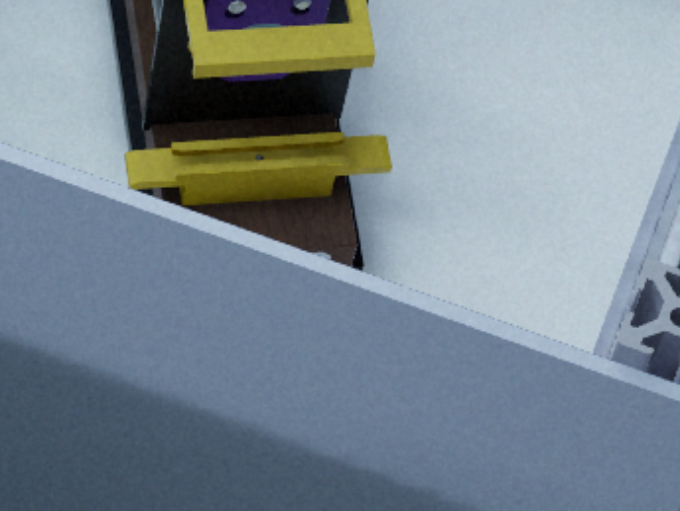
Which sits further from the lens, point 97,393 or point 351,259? Point 351,259
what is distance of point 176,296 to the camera Roughly 1.22 m
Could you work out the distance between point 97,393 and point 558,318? Roughly 0.99 m
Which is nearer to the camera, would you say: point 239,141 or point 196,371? Point 196,371
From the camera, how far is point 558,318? Roughly 2.25 m
